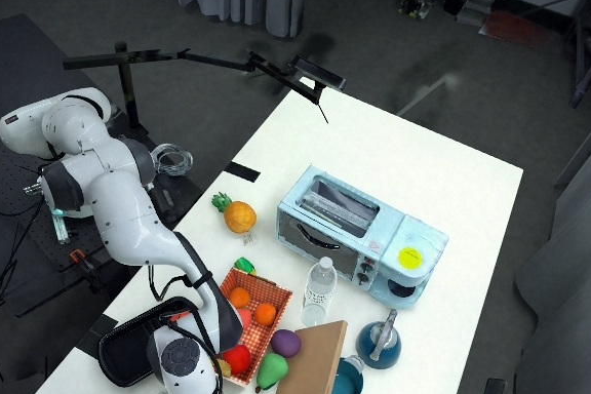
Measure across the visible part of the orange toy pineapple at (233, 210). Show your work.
Actual size ≈ 17.7 cm
Edges: (218, 190), (252, 233)
Size in pixels = √((252 − 218)² + (233 − 190)²) = 55 px
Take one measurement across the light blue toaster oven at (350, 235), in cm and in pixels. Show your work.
Actual size ≈ 44.5 cm
Edges: (282, 200), (430, 276)
Size in pixels = √((430 − 282)² + (276 − 200)²) = 166 px
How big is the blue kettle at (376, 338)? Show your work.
Actual size ≈ 12.4 cm
Edges: (374, 321), (382, 369)
Size in pixels = √((382 − 374)² + (369 − 321)²) = 49 px
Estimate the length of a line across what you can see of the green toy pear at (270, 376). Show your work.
Actual size ≈ 8.5 cm
Edges: (266, 389), (278, 355)
Size in pixels = √((278 − 266)² + (389 − 355)²) = 36 px
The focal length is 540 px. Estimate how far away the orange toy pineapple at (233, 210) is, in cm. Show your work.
Depth = focal length × actual size / size in pixels = 540 × 17.7 / 55 = 173.8 cm
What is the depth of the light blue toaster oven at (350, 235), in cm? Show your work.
Depth = focal length × actual size / size in pixels = 540 × 44.5 / 166 = 144.8 cm
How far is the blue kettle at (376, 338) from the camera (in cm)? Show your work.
Depth = focal length × actual size / size in pixels = 540 × 12.4 / 49 = 136.7 cm
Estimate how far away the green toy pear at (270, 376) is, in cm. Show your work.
Depth = focal length × actual size / size in pixels = 540 × 8.5 / 36 = 127.5 cm
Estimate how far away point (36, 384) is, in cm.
196.8
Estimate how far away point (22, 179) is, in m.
1.661
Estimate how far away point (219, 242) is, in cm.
159.8
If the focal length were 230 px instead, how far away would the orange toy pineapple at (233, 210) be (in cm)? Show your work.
Depth = focal length × actual size / size in pixels = 230 × 17.7 / 55 = 74.0 cm
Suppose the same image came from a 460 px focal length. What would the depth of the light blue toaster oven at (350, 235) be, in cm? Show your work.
Depth = focal length × actual size / size in pixels = 460 × 44.5 / 166 = 123.3 cm
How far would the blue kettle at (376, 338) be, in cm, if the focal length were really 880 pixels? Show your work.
Depth = focal length × actual size / size in pixels = 880 × 12.4 / 49 = 222.7 cm
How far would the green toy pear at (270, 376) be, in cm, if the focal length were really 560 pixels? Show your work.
Depth = focal length × actual size / size in pixels = 560 × 8.5 / 36 = 132.2 cm
